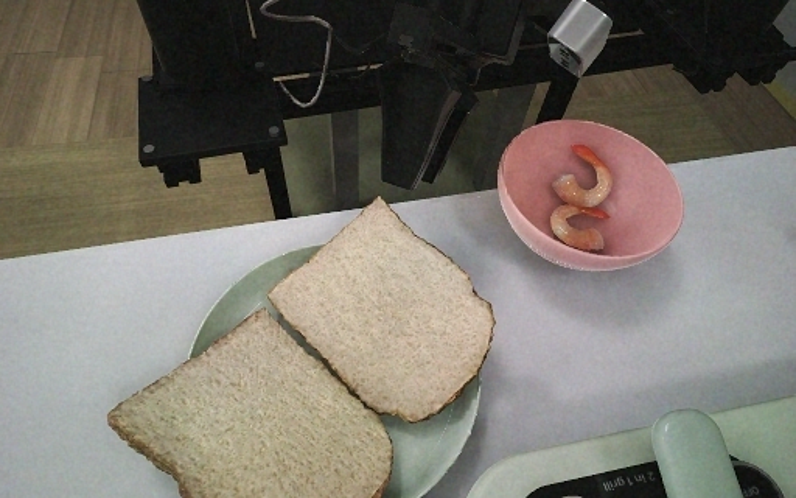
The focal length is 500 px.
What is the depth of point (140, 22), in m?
1.76
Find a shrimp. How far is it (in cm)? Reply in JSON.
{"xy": [574, 192], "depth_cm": 39.9}
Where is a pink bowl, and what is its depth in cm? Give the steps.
Location: (653, 198)
Opposite edges: (499, 195), (682, 195)
Span in pixels = 682 - 499 = 183 px
Actual span ≈ 13.5 cm
Distance from the camera = focal length · actual span / span in pixels = 500 · 13.5 / 183 = 36.9 cm
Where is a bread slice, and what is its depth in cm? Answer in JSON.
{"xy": [229, 433], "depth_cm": 26.4}
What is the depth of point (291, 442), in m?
0.27
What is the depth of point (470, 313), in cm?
30.8
